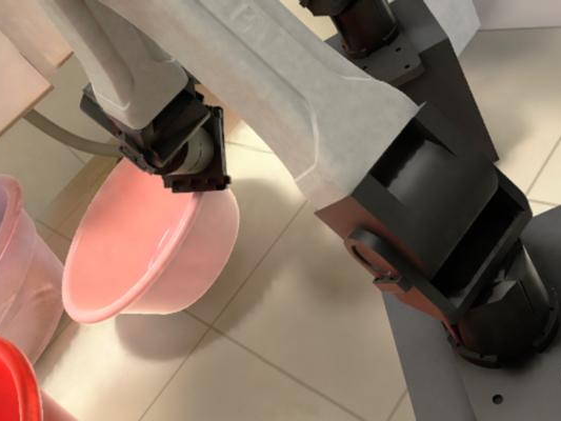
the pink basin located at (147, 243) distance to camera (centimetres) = 94.1
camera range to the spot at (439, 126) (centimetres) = 29.7
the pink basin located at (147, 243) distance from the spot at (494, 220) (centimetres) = 69.6
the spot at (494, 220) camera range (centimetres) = 33.2
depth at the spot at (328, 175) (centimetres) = 28.7
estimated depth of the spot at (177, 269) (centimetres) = 72.2
